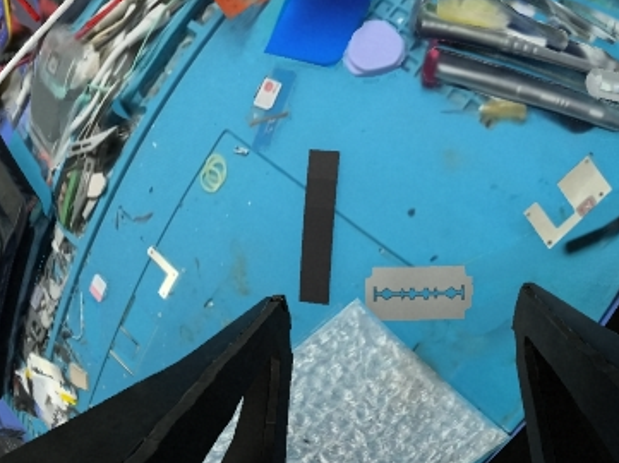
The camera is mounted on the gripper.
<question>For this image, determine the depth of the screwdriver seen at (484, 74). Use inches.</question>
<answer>4.8</answer>
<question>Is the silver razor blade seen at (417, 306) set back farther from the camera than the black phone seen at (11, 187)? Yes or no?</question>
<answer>no</answer>
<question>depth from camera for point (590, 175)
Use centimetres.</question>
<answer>12.2</answer>
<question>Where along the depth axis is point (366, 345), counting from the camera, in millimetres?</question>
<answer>145</answer>
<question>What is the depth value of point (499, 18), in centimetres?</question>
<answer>10.5</answer>
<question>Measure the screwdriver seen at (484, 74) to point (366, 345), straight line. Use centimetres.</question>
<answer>11.2</answer>
